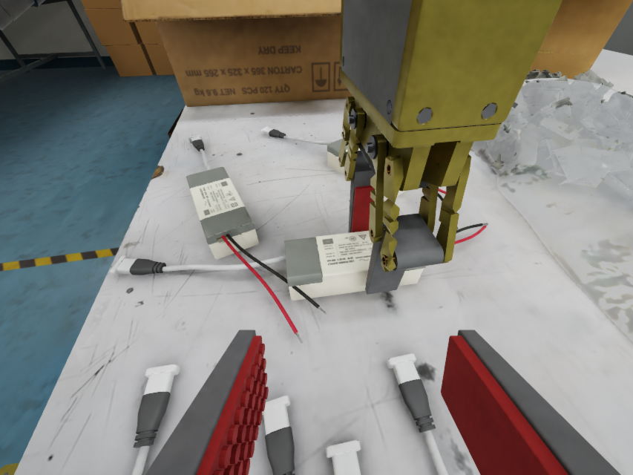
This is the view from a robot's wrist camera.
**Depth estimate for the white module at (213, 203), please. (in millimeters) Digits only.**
242

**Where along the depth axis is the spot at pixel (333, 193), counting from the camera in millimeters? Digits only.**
295

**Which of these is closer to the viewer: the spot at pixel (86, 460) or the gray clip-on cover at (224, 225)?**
spot at pixel (86, 460)

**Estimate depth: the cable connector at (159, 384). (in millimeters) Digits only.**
155

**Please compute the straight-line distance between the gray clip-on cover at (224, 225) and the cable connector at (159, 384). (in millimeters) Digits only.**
117

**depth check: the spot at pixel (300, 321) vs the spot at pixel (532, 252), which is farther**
spot at pixel (532, 252)

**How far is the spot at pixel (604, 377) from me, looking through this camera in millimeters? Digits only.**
154

